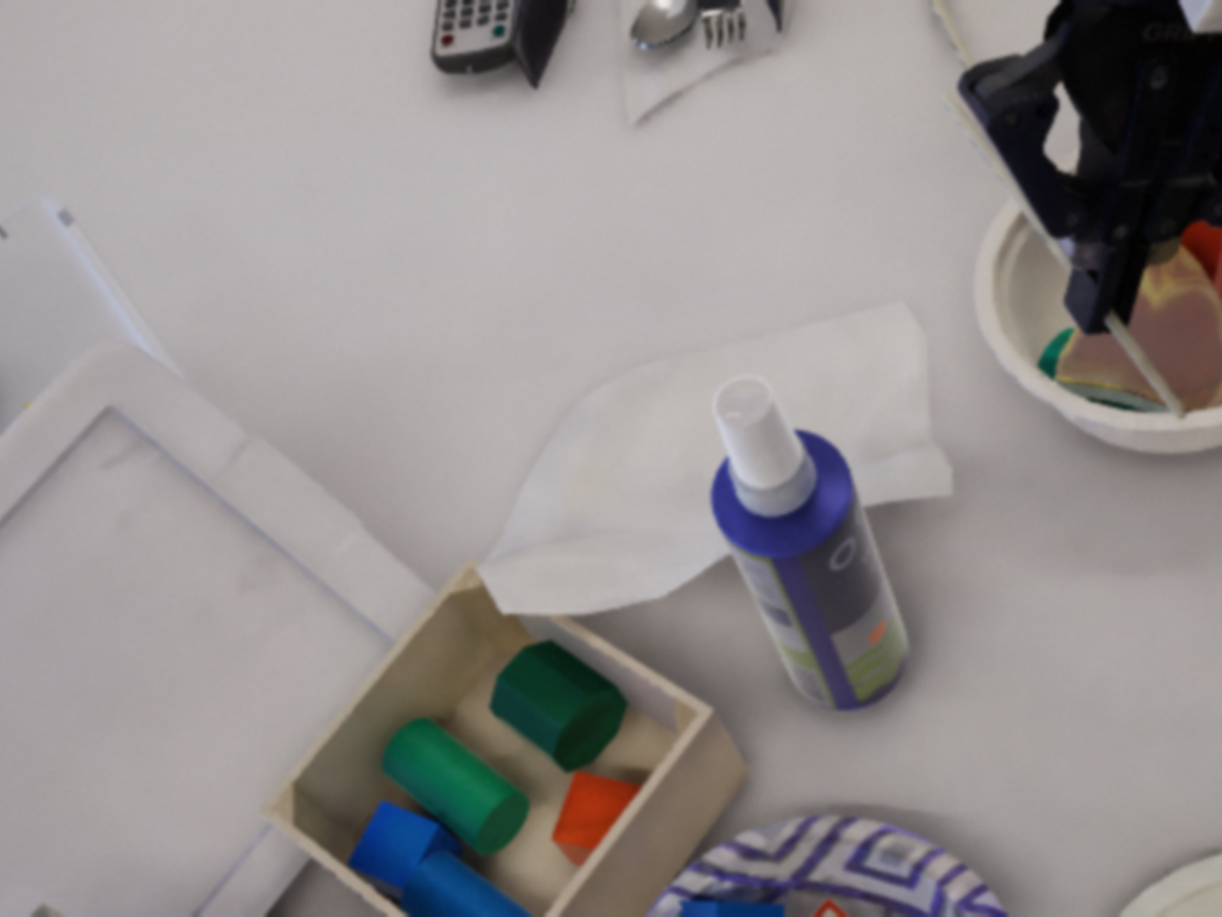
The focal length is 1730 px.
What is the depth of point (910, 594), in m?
0.72
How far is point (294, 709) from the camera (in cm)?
71.6
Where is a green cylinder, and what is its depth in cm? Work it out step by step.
Location: (490, 806)
Edges: (393, 736), (516, 835)
Span in the image = √((516 - 393)² + (835 - 736)²) = 158 px
Actual span ≈ 6.5 cm
Depth = focal length × actual span / span in the image = 1730 × 6.5 / 158 = 71.2 cm
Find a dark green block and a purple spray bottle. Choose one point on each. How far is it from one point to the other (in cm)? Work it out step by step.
Dark green block: pixel (558, 706), depth ≈ 69.0 cm
Purple spray bottle: pixel (815, 515), depth ≈ 59.1 cm
Offset in the image plane ≈ 12.3 cm
Depth offset = 69.0 - 59.1 = 9.9 cm
Distance = √(offset in the image plane² + depth offset²) = √(12.3² + 9.9²) = 15.8 cm
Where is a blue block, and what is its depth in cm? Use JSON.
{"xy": [408, 836], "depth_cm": 68.6}
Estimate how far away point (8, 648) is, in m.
0.69
